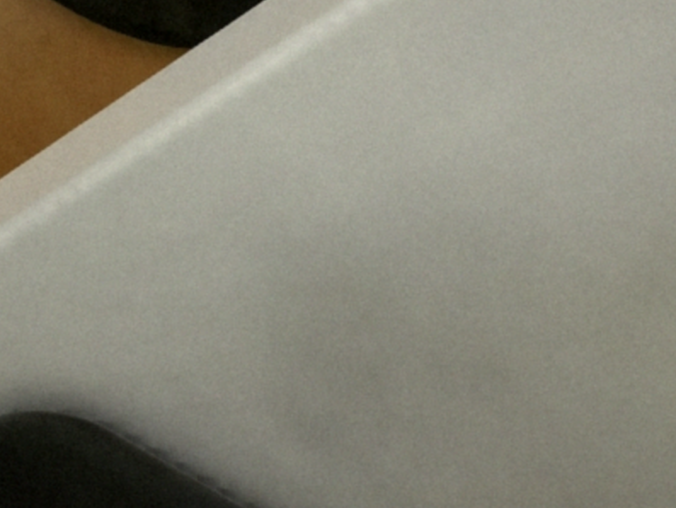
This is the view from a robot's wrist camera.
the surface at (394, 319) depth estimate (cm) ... 29.5
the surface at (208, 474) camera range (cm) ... 34.2
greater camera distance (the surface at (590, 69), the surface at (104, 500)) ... surface at (104, 500)
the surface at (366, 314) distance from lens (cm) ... 29.5
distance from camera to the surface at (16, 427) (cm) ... 31.0
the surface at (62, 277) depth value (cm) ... 29.2
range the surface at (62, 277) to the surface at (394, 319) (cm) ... 8.9
